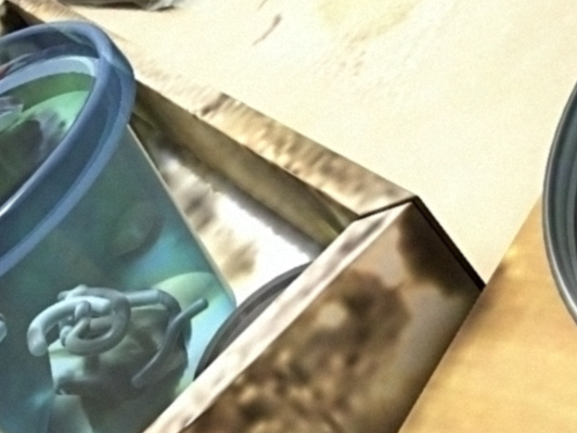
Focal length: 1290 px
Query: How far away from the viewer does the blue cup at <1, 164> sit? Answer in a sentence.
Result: Along the camera's viewing axis, the blue cup at <1, 164> is 0.265 metres out.
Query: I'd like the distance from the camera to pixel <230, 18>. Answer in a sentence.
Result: The depth of pixel <230, 18> is 0.378 metres.
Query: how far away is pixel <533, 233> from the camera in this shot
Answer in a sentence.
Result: The depth of pixel <533, 233> is 0.188 metres.
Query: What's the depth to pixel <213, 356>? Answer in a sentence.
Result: From the viewpoint of this photo, pixel <213, 356> is 0.225 metres away.
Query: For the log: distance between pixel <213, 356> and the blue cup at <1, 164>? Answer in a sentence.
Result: In the real scene, pixel <213, 356> and the blue cup at <1, 164> are separated by 0.070 metres, point to point.
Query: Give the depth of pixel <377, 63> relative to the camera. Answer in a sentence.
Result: Seen from the camera, pixel <377, 63> lies at a depth of 0.303 metres.
